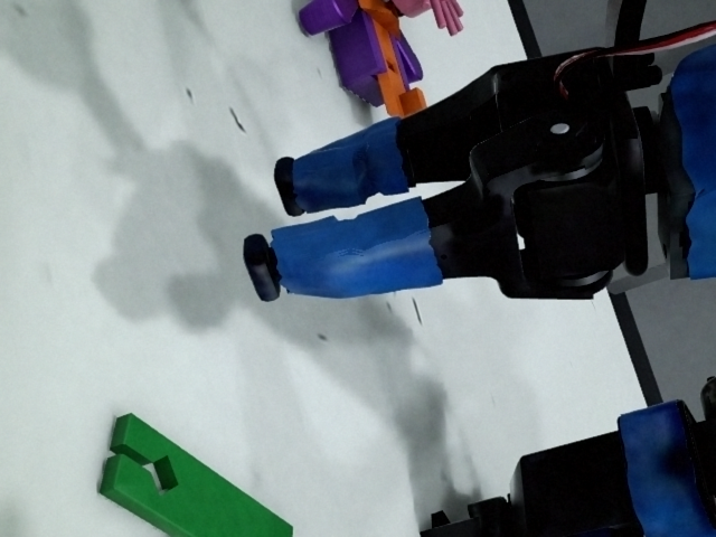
distance from camera to the green notched bar at (x=186, y=502)?
0.253 m
Work out which of the orange slotted bar at (x=404, y=107) and point (x=218, y=187) is closer to the camera.
Point (x=218, y=187)
how far away is point (x=370, y=271) from the camera in this shot
0.227 m
Taking depth into account, what's the distance between the green notched bar at (x=186, y=502) and the orange slotted bar at (x=404, y=107)?
0.296 m
Compare point (x=562, y=152) with point (x=256, y=47): which one is closer to the camera?
Point (x=562, y=152)
